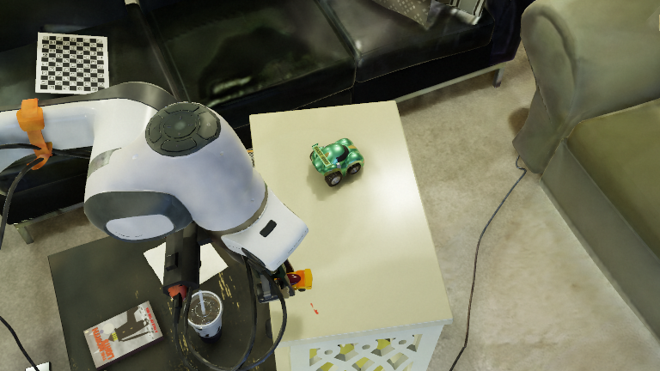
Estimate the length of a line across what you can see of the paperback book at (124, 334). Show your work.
Actual size ~ 17.2 cm
Endpoints: (90, 351), (156, 320)
Size in the image = sqrt((156 - 90)**2 + (351 - 320)**2) = 73 px
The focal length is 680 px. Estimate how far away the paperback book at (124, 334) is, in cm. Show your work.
Depth = focal length * actual size / size in the image = 680 * 17.2 / 73 = 160.2 cm
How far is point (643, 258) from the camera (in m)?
2.053
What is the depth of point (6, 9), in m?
2.196
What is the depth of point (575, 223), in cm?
231.2
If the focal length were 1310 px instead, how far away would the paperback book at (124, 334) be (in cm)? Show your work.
Depth = focal length * actual size / size in the image = 1310 * 17.2 / 73 = 308.7 cm
